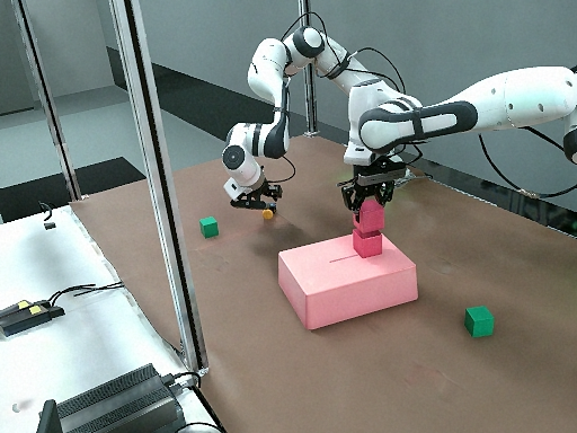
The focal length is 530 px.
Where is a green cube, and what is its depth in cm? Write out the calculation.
Pixel: (478, 321)
Opposite edges: (478, 306), (478, 337)
Size in pixels = 337 - 306 = 31 px
Real size ≈ 7.2 cm
Depth = focal length × real size / size in pixels = 530 × 7.2 / 31 = 123.1 cm
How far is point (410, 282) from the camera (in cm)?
139.1
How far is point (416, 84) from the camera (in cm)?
268.3
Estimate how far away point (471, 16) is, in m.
2.29
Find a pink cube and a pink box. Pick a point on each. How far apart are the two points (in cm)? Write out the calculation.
Pink cube: at (373, 211), depth ≈ 136.4 cm
Pink box: at (318, 276), depth ≈ 136.6 cm
Offset in the image plane ≈ 21.8 cm
Depth offset = 136.6 - 136.4 = 0.2 cm
Distance = √(offset in the image plane² + depth offset²) = √(21.8² + 0.2²) = 21.8 cm
